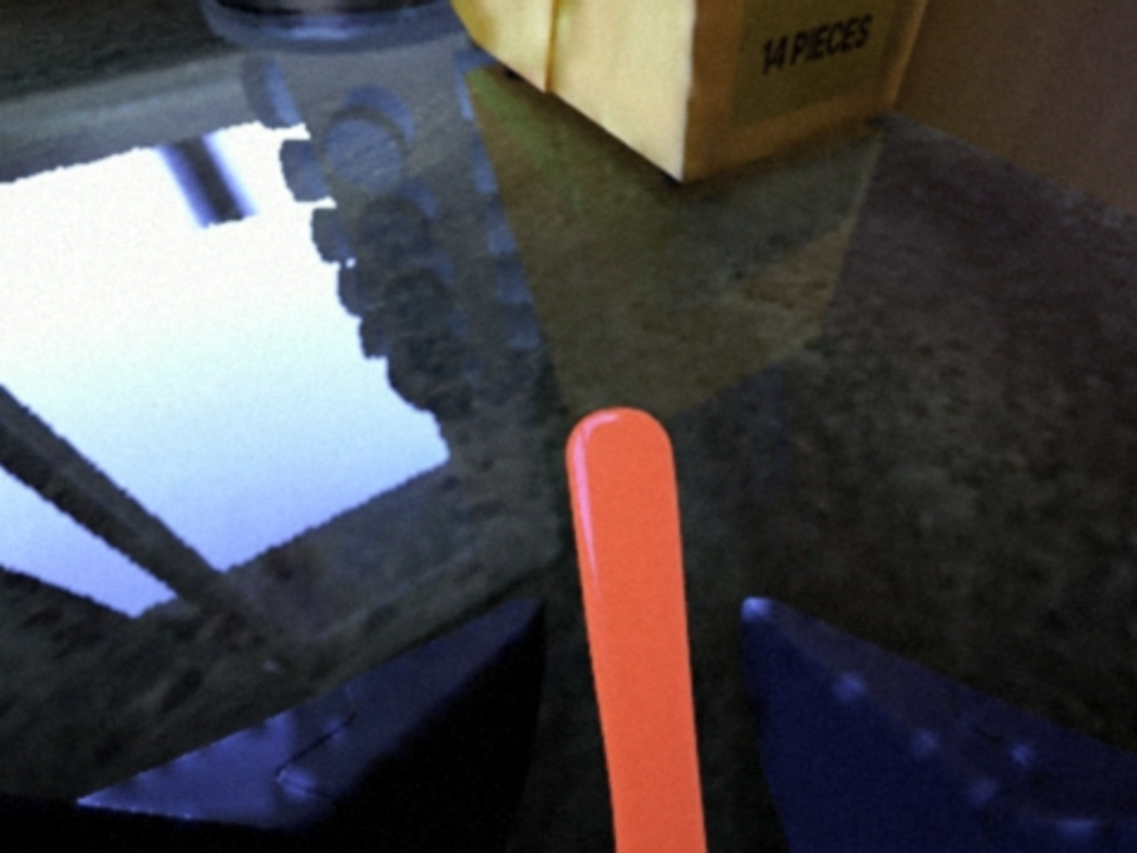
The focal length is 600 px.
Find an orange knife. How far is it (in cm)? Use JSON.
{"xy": [607, 491], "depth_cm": 11.8}
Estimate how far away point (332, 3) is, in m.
0.307
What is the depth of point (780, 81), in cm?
19.1
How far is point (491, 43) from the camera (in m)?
0.263
